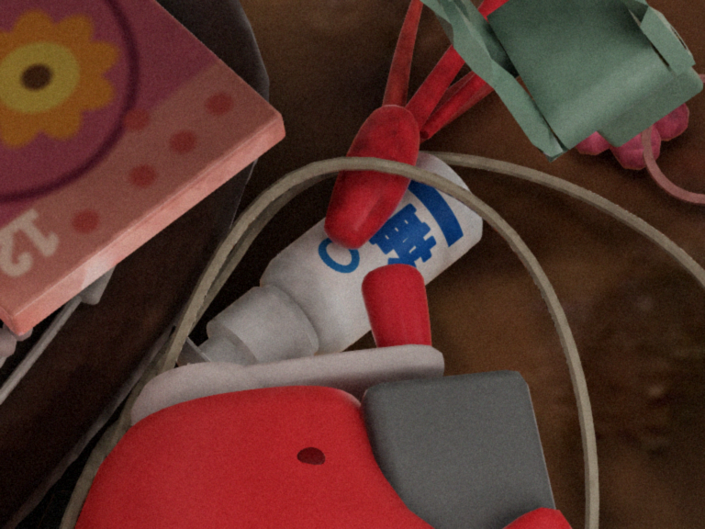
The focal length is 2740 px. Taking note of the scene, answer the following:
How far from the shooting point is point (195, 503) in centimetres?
49.2

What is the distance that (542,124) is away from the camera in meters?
0.504

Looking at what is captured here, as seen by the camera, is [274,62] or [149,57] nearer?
[149,57]

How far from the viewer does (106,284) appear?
0.547 metres

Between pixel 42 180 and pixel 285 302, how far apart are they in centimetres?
6.8

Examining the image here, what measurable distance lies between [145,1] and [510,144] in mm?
109

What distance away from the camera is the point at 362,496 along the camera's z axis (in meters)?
0.496

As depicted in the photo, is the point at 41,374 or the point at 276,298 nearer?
the point at 41,374

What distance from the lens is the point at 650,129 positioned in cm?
61.4

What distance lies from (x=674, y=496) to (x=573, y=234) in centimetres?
6.9

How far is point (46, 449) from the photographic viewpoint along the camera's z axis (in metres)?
0.548

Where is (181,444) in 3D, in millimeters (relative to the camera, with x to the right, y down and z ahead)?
(-31, 33, 502)

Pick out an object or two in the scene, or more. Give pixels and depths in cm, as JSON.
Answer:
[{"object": "beige cord", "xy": [198, 300], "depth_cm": 56.4}]

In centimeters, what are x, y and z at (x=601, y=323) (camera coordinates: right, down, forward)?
(5.5, 1.3, 60.2)

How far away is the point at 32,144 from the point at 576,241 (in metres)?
0.136

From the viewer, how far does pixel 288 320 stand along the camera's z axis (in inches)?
22.72

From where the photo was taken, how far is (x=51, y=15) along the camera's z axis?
55.8 cm

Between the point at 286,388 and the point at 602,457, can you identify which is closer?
the point at 286,388
